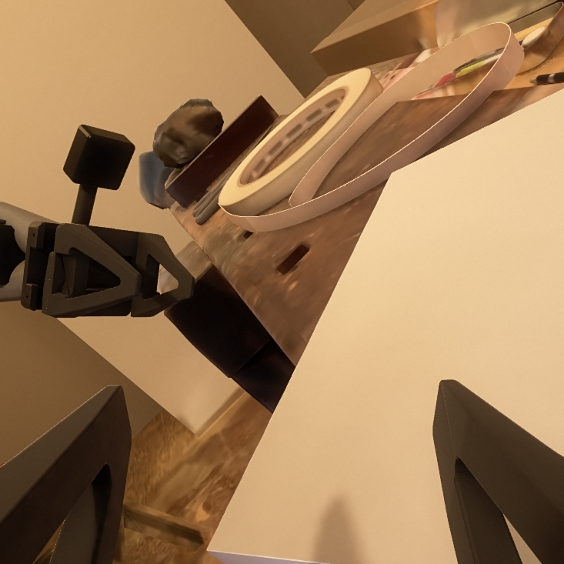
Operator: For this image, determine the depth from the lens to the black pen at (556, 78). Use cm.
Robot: 48.7 cm
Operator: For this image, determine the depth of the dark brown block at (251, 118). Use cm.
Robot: 91.9 cm
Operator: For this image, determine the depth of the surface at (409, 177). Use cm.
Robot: 35.7 cm
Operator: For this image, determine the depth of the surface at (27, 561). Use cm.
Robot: 7.5 cm
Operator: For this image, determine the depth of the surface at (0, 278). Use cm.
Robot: 50.1 cm
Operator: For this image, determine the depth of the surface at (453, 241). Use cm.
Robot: 27.0 cm
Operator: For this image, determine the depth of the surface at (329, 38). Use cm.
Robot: 117.9 cm
